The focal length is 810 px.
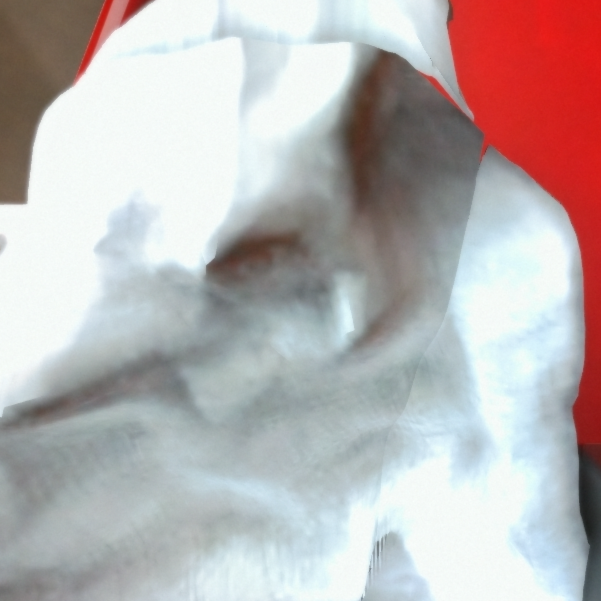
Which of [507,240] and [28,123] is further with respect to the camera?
[28,123]

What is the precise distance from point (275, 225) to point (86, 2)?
0.11 metres

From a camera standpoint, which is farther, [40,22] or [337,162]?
[40,22]

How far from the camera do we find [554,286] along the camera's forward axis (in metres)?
0.06

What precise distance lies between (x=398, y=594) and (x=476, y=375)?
0.03 m

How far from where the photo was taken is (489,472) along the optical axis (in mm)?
68

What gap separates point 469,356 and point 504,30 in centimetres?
7.8

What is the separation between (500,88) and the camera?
121mm

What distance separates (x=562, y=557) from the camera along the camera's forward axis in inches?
2.41

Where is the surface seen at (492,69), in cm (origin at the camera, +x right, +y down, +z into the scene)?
(2.9, -3.5, 12.1)

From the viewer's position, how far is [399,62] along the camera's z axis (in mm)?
52

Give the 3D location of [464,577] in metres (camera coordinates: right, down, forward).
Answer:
(0.015, 0.025, 0.071)

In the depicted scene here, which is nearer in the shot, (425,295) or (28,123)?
(425,295)

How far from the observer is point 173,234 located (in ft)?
0.14

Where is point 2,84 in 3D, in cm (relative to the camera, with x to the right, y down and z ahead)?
(-5.1, -3.7, 13.7)

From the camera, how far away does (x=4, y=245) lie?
0.07 meters

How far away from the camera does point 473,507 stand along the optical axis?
0.07m

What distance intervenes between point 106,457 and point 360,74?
0.101 feet

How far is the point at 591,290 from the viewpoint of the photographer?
0.12 metres

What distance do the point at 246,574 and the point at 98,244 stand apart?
32 mm
